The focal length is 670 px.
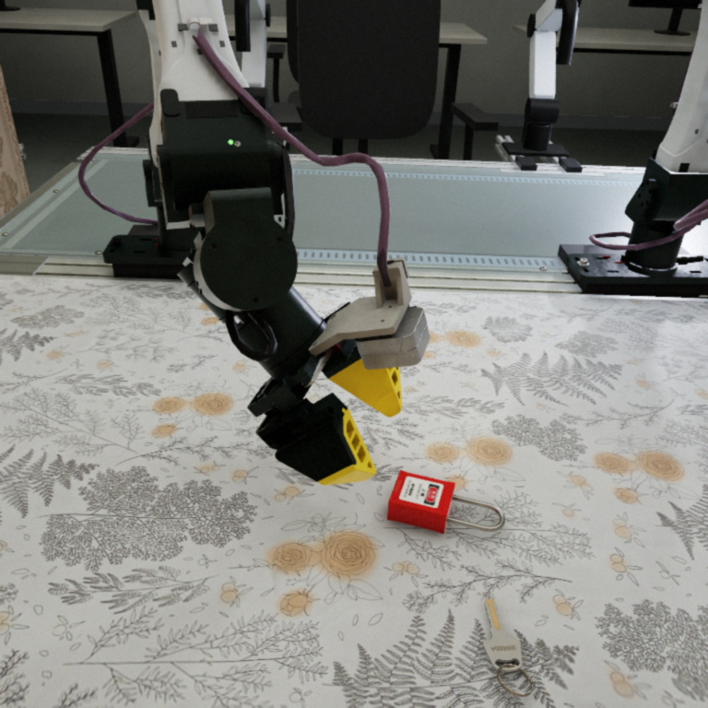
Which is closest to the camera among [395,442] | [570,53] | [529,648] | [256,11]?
[529,648]

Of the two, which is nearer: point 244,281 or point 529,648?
point 244,281

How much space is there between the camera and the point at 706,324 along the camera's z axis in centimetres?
81.0

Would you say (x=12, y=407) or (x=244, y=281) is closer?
(x=244, y=281)

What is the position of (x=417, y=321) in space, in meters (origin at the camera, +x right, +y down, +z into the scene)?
(0.042, -0.022, 0.445)

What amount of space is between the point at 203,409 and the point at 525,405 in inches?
12.25

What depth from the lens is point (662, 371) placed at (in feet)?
2.349

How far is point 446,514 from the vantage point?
0.498m

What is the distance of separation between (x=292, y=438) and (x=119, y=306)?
16.50 inches

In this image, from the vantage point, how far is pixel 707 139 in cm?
74.6

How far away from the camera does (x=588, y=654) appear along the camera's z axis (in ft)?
1.398

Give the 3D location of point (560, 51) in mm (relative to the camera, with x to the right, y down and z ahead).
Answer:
(389, -572, 1259)

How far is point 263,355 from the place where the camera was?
43.1 centimetres

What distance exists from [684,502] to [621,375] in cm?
18.8

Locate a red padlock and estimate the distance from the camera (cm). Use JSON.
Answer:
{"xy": [420, 498], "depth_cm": 51.2}

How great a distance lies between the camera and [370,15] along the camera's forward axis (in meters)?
2.104

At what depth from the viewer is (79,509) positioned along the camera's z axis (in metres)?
0.517

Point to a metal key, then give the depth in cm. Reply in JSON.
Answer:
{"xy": [497, 647], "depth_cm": 42.4}

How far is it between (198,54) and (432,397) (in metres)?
0.369
